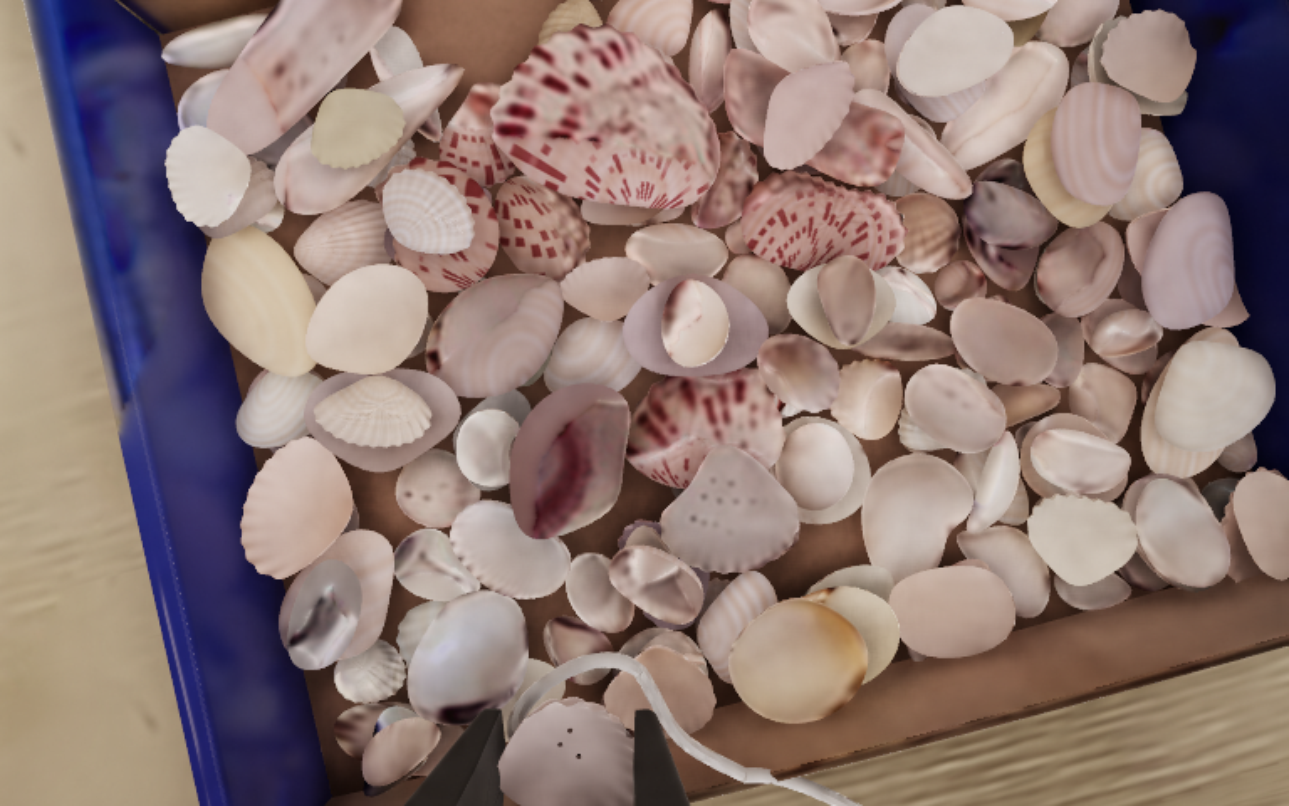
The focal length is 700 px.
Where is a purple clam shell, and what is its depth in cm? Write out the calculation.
Position in the image: (581, 454)
Edge pixels: (557, 537), (578, 384)
Size in pixels = sqrt((578 - 557)^2 + (537 - 384)^2) = 154 px
Physical size: about 3.7 cm
Distance from the camera = focal length * physical size / size in pixels = 700 * 3.7 / 154 = 16.8 cm
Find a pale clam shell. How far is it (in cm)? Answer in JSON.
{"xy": [1157, 452], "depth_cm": 17.4}
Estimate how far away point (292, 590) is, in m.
0.174
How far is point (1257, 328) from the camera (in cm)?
17.1
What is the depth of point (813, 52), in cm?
17.6
